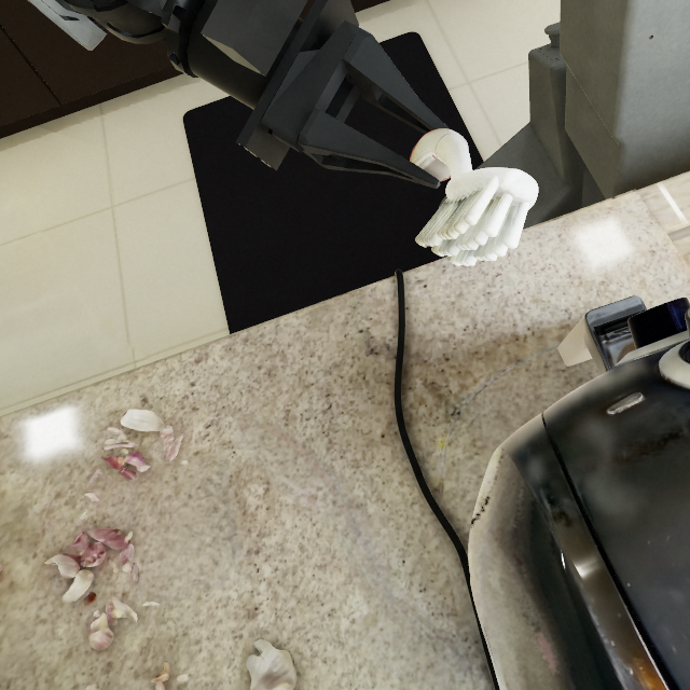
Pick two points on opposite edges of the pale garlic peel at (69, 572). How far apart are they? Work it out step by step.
Physical size: about 3.6 cm
Endpoints: (62, 554), (80, 597)
Size in pixels = sqrt((80 - 62)^2 + (597 - 554)^2) = 47 px
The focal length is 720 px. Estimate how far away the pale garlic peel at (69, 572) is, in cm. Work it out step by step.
Distance from the camera = focal length * physical size / size in pixels = 720 * 3.6 / 47 = 55.1 cm
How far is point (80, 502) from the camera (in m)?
0.588
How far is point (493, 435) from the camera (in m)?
0.560
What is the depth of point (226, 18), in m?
0.314
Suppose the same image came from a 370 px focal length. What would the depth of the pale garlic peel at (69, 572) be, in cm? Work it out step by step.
Distance from the camera = focal length * physical size / size in pixels = 370 * 3.6 / 47 = 28.3 cm
